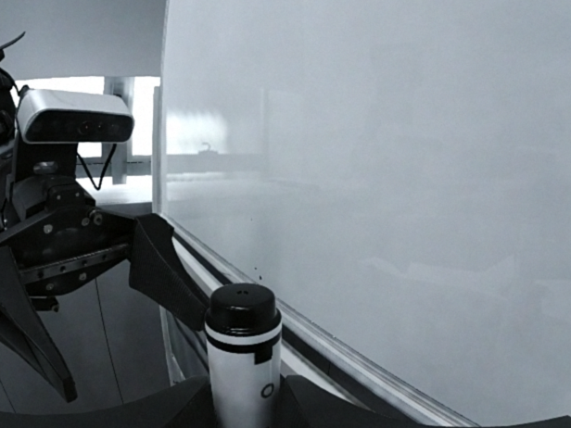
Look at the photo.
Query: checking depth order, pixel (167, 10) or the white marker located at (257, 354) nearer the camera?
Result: the white marker located at (257, 354)
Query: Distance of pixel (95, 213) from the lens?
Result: 6.0 inches
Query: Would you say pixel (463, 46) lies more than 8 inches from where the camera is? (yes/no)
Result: no
